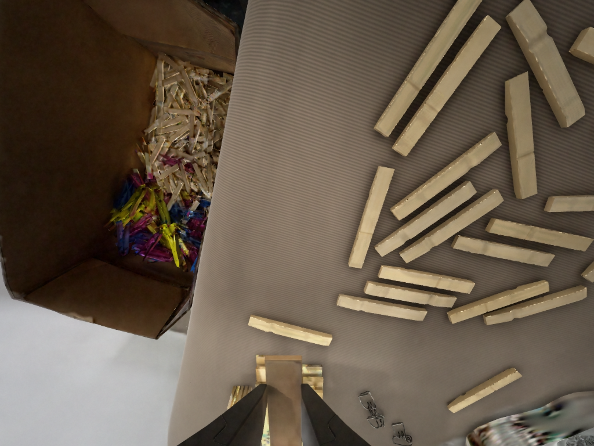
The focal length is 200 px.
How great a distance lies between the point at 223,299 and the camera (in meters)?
0.173

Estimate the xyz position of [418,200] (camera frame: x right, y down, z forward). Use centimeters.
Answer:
(8.1, -1.5, 13.6)

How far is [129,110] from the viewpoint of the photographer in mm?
412

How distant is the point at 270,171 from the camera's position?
5.38 inches

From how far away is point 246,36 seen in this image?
125 millimetres

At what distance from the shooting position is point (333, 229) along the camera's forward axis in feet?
0.491

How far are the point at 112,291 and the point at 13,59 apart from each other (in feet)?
1.198

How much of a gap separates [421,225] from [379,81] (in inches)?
3.73

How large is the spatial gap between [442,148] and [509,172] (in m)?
0.050

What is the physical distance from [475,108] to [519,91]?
0.020 metres

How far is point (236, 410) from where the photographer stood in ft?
0.265

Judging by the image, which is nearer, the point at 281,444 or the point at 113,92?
the point at 281,444

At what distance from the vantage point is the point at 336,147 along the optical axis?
0.430 feet

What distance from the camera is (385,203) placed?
143 millimetres

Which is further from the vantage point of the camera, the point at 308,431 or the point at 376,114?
the point at 376,114

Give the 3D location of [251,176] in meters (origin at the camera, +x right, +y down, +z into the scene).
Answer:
(-0.031, -0.031, 0.139)

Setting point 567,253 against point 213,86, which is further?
point 213,86
